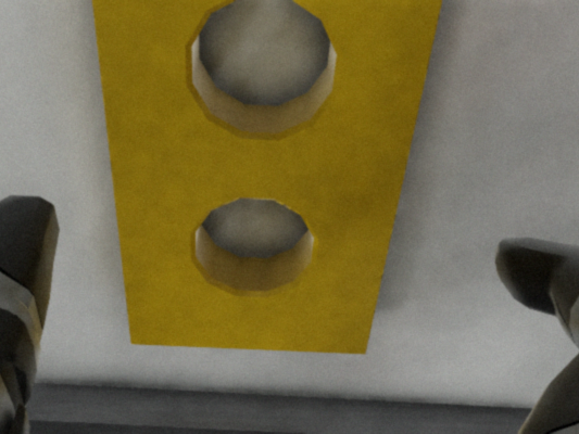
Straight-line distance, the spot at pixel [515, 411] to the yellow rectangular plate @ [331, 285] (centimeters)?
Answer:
8.7 cm
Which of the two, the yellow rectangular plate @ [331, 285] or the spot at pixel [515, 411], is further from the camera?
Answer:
the spot at pixel [515, 411]
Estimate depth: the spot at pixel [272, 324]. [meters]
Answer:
0.144 m
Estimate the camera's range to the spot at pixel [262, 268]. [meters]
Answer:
0.145 m
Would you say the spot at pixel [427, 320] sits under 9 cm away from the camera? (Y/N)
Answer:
N
